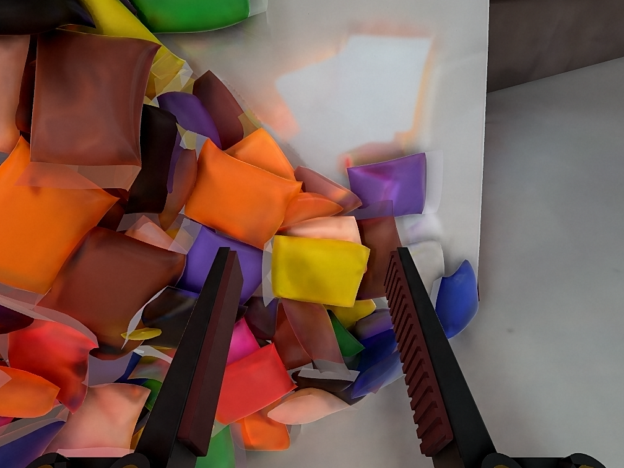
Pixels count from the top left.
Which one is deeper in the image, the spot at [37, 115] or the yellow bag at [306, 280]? yellow bag at [306, 280]
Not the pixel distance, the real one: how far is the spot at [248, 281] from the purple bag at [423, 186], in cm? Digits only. 13.9
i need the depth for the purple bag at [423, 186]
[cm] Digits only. 21.4
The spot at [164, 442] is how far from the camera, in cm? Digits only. 7.7
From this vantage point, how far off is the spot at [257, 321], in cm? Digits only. 23.0
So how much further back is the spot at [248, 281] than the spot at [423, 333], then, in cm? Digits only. 9.9
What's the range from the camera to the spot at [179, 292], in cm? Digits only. 16.9
